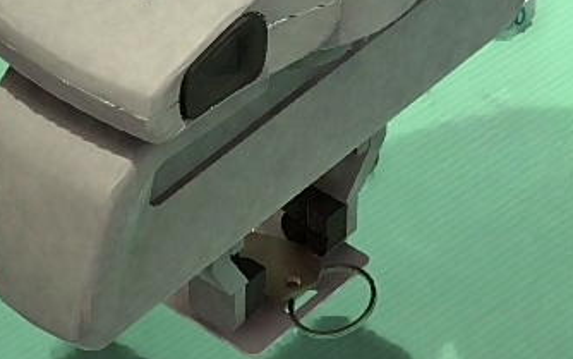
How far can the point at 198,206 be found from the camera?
1003mm

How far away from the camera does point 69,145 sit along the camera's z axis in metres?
0.963

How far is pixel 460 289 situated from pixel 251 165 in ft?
0.583

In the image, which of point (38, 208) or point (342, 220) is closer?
point (38, 208)

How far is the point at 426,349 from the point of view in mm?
1157

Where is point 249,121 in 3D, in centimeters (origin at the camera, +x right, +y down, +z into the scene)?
(-1.0, -1.6, 101.0)

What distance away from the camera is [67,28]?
0.950 m

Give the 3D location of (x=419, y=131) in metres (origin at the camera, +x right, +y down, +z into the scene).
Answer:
(0.044, -0.016, 1.233)

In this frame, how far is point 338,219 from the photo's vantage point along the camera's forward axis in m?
1.089

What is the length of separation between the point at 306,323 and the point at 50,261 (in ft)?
0.657

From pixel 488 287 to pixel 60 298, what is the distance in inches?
9.07

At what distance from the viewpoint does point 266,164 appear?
102.2cm

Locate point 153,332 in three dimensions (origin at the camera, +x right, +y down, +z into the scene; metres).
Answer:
(-0.042, 0.048, 1.163)

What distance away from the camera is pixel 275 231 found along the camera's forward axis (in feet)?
3.622

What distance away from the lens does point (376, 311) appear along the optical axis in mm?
1169

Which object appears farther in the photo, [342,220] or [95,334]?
[342,220]

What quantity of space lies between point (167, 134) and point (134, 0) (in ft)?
0.117

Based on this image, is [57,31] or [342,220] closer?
[57,31]

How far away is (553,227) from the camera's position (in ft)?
3.930

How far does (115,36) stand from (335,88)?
0.347 feet
